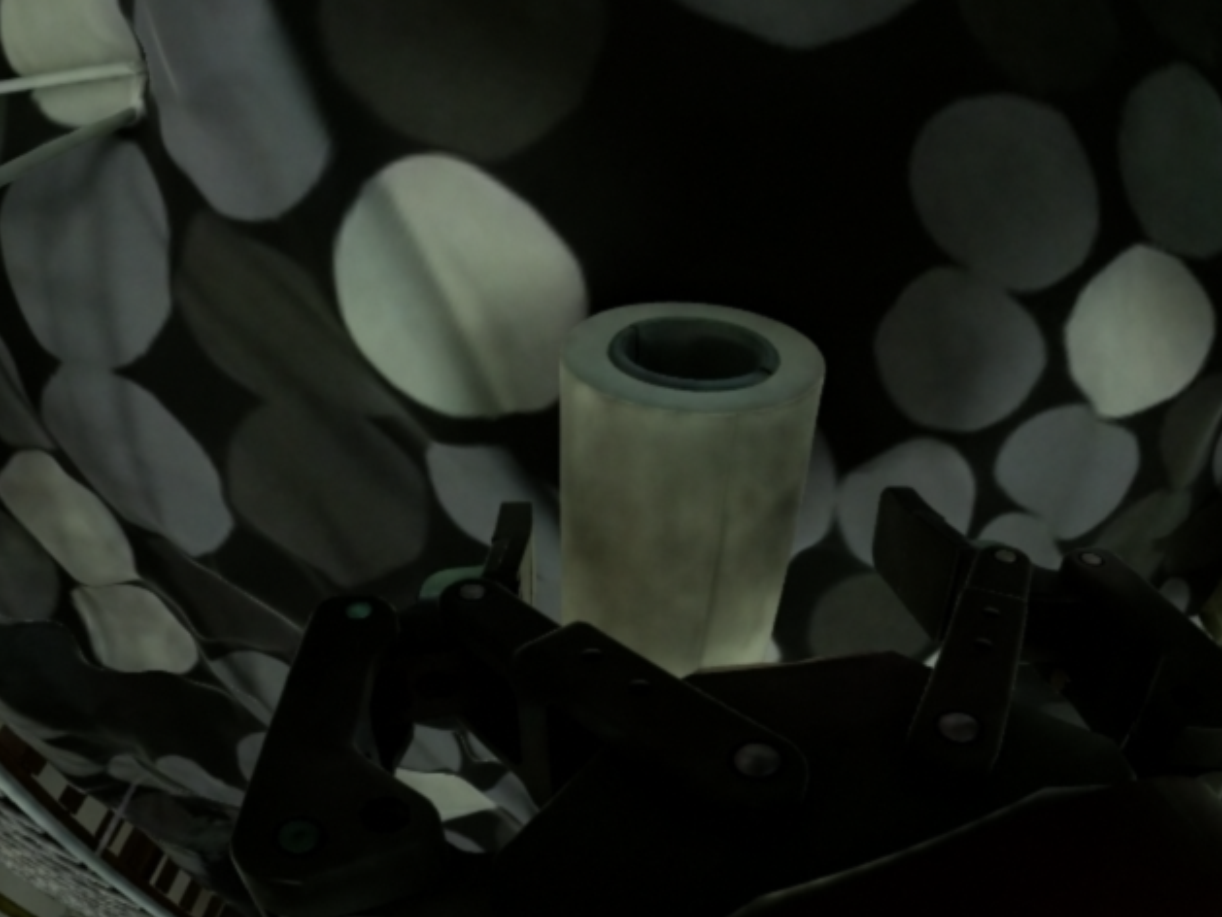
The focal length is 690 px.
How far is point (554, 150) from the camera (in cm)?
17.5
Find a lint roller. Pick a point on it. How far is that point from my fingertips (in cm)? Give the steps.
Where the fingertips would meet: at (703, 511), depth ≈ 16.8 cm
Lint roller: at (721, 451), depth ≈ 13.1 cm
Forward = object depth - fingertip depth = 13.1 - 16.8 = -3.7 cm
Right of the fingertips ≈ -0.3 cm
Down from the fingertips ≈ -1.9 cm
Straight-line distance = √(forward² + right² + down²) = √((-3.7)² + (-0.3)² + (-1.9)²) = 4.2 cm
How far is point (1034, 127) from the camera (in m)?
0.139
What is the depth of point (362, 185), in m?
0.177
